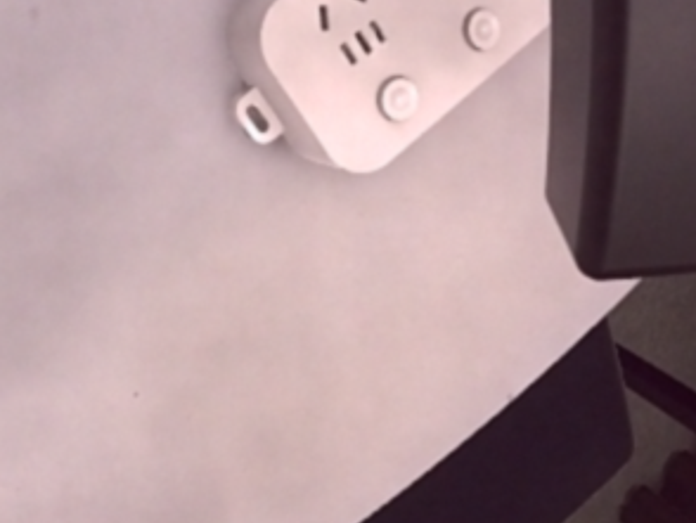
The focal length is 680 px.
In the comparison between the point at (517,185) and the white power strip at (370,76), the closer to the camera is the white power strip at (370,76).
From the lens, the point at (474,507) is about 71.6 centimeters away.
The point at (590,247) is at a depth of 8.3 centimeters.
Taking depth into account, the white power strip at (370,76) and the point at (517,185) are 11.1 centimeters apart.
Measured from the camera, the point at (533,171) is 30.0 centimeters away.
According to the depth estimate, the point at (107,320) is 23.1 centimeters from the camera.
